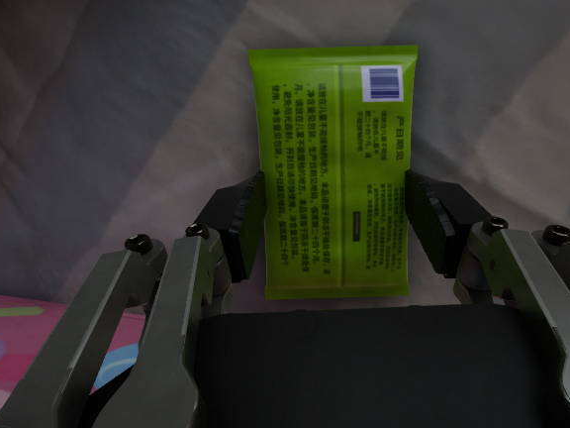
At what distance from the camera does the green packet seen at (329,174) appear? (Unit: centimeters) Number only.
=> 11.3
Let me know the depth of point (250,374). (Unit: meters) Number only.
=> 0.042
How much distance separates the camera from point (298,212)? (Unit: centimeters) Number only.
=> 11.7
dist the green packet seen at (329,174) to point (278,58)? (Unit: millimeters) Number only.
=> 52
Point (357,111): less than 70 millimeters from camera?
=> Nope.
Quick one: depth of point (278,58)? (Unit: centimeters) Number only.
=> 11.6
